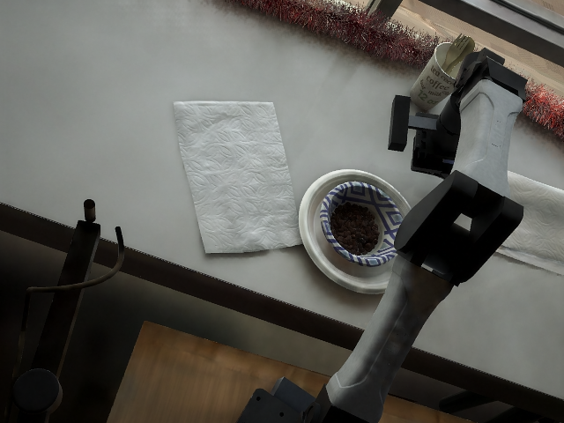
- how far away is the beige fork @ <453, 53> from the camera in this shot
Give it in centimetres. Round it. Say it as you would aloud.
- One hundred centimetres
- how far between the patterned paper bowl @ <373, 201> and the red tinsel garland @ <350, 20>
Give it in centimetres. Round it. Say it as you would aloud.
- Forty centimetres
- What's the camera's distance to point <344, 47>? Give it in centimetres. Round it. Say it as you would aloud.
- One hundred seven centimetres
